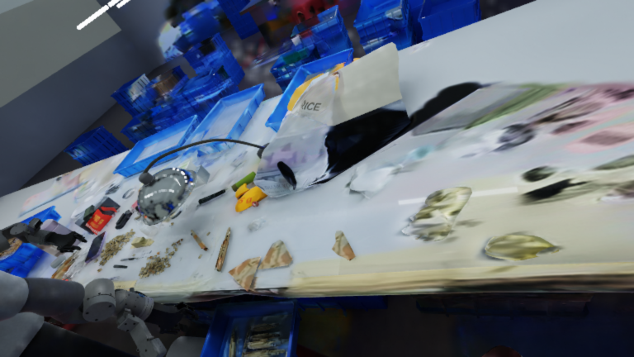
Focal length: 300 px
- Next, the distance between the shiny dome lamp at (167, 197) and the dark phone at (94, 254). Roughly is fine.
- roughly 68 centimetres
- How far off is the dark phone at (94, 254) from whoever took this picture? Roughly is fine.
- roughly 137 centimetres
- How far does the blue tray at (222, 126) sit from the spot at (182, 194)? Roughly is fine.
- roughly 80 centimetres
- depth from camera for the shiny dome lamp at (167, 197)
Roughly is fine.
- roughly 102 centimetres
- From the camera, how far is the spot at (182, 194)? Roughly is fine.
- roughly 104 centimetres
